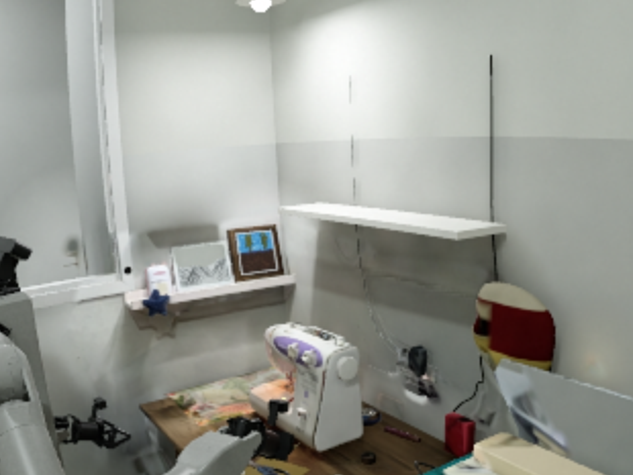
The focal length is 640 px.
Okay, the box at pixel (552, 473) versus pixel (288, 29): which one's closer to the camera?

box at pixel (552, 473)

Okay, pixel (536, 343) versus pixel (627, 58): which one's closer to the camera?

pixel (627, 58)

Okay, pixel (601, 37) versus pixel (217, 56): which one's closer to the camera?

pixel (601, 37)

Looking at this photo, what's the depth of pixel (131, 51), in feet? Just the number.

6.4

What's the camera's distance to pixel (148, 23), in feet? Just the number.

6.4

